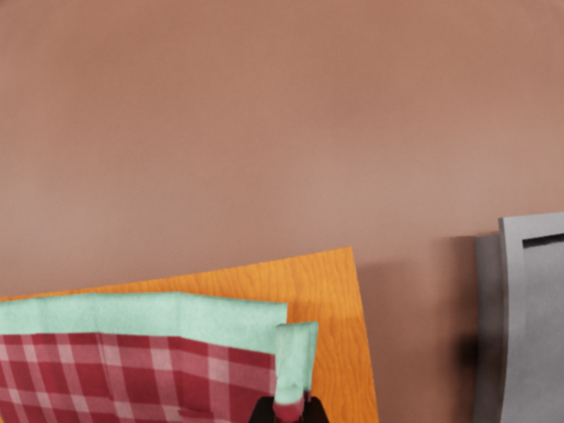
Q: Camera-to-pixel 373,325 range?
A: 28.0 cm.
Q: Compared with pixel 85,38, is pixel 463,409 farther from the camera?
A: Nope.
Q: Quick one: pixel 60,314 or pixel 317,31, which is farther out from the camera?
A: Pixel 317,31.
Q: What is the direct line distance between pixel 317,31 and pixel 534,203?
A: 34.0 cm.
